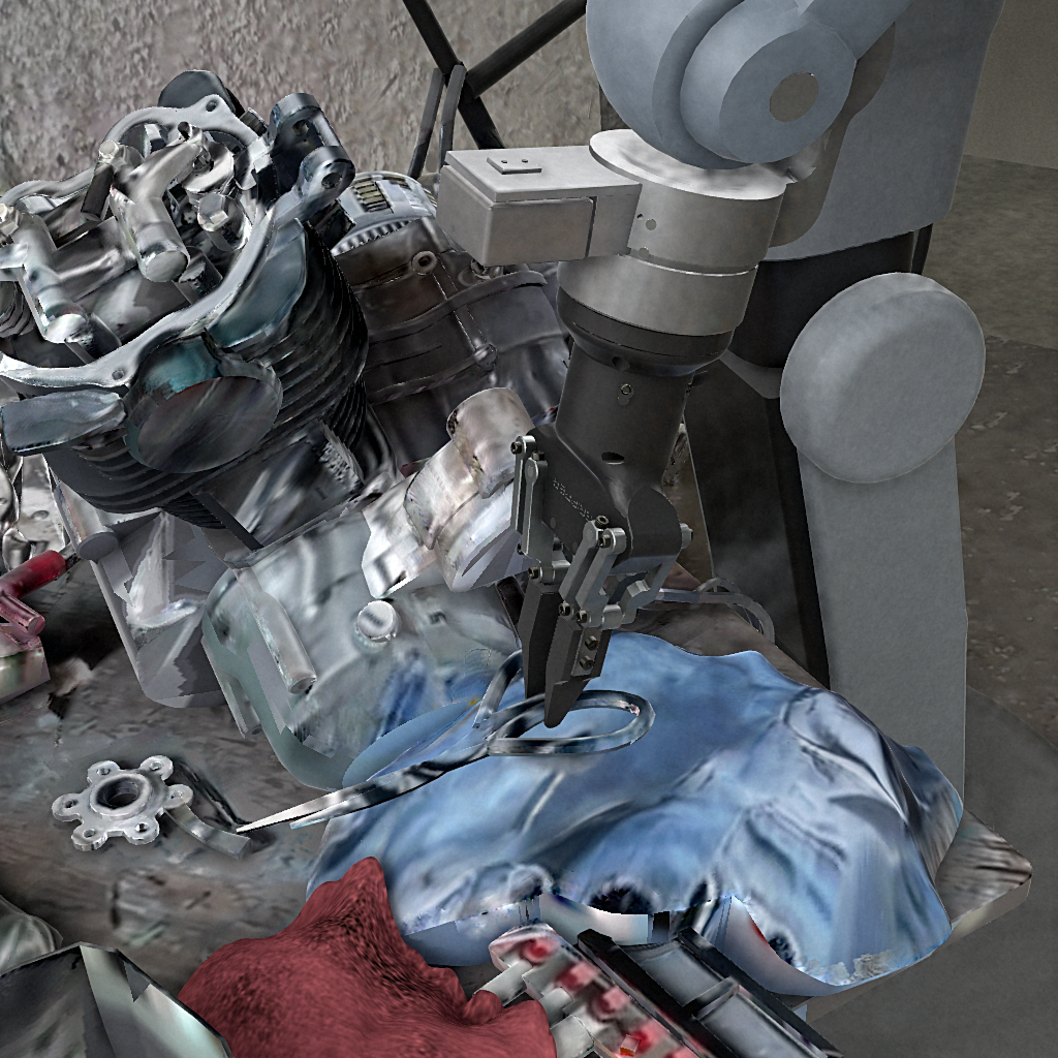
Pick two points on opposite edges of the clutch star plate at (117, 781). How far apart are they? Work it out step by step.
Actual span ≈ 6.9 cm
Edges: (71, 838), (173, 767)
Span in pixels = sqrt((173 - 71)^2 + (838 - 767)^2) = 124 px
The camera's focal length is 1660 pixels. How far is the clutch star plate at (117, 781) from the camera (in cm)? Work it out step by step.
Distance = focal length * actual span / span in pixels = 1660 * 6.9 / 124 = 92.4 cm
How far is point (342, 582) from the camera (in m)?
0.825
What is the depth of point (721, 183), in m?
0.616
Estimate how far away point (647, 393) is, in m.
0.637
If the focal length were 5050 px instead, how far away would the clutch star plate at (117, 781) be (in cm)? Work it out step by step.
Distance = focal length * actual span / span in pixels = 5050 * 6.9 / 124 = 281.0 cm
